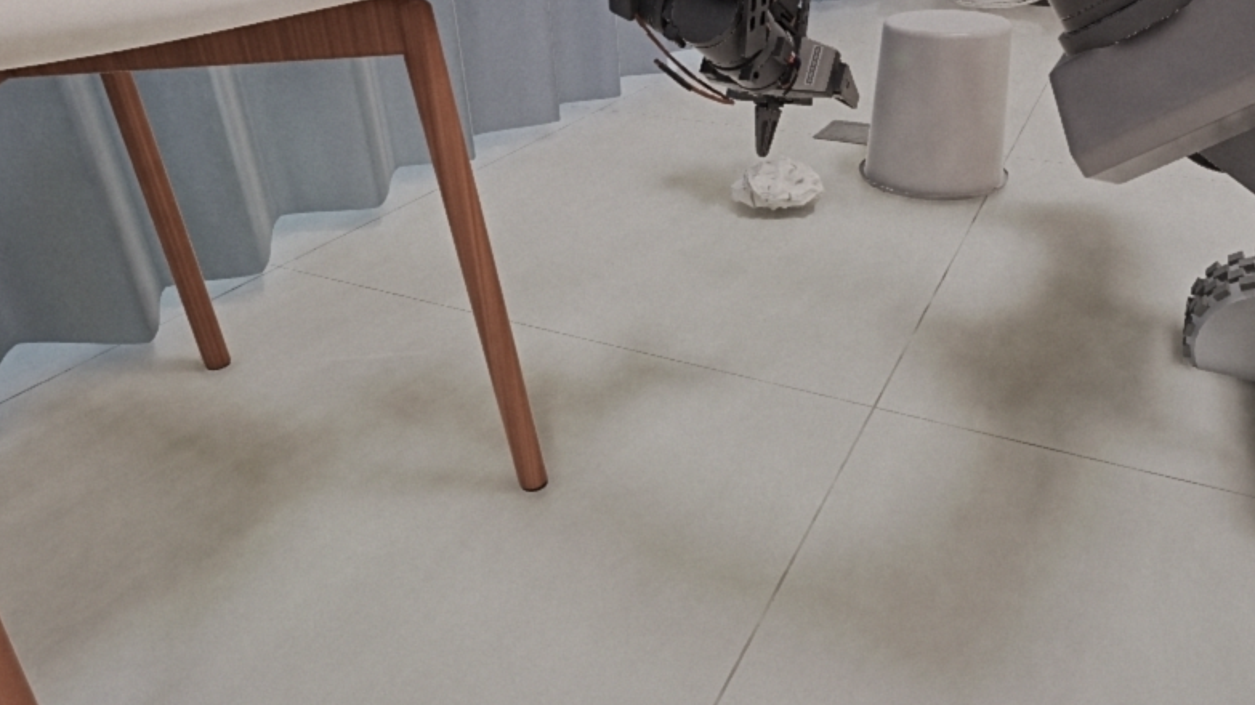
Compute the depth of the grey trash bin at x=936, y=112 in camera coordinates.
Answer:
1.28 m
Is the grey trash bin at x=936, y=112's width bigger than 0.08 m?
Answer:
Yes
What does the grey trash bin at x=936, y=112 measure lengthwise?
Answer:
0.29 m
